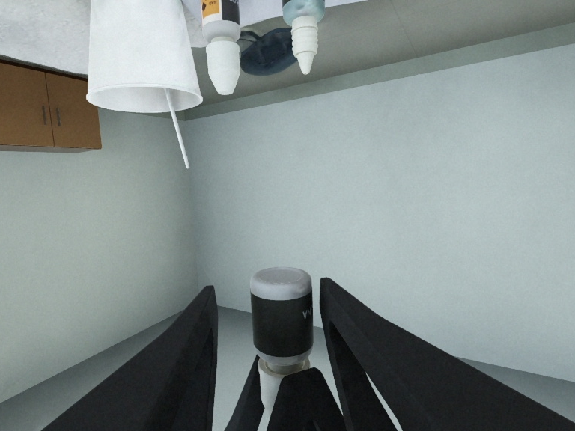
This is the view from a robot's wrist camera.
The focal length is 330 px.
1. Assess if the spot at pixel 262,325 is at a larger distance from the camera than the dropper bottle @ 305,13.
No
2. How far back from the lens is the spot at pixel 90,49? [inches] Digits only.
6.9
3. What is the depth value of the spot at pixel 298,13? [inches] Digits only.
6.5
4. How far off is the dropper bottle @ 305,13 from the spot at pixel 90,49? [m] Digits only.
0.121
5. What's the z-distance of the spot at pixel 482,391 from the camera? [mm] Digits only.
56
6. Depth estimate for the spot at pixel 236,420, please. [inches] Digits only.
5.1
